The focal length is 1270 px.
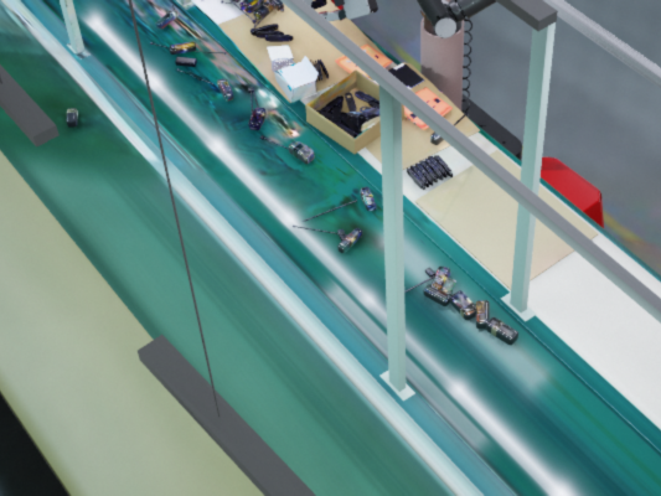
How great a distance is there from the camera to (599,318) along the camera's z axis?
3.816 m

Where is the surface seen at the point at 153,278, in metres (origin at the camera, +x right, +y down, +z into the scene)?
(-0.561, 0.096, 4.024)

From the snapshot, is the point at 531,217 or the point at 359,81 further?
the point at 359,81

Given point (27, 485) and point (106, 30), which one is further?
point (106, 30)

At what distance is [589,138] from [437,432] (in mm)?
2204

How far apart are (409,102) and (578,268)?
4.526 ft

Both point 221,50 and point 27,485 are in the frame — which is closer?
point 27,485

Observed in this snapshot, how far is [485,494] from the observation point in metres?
3.446

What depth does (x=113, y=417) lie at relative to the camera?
3.675 m

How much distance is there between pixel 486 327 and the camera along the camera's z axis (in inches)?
149.60

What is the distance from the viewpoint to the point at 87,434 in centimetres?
364.1

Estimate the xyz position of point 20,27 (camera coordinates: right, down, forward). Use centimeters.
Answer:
(-119.4, -84.8, 489.3)

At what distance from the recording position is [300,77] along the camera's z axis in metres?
4.502

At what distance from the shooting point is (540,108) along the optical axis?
3214 millimetres

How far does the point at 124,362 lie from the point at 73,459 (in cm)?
34.9

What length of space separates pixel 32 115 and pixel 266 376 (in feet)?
4.313

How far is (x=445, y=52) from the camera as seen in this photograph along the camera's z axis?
4621 millimetres
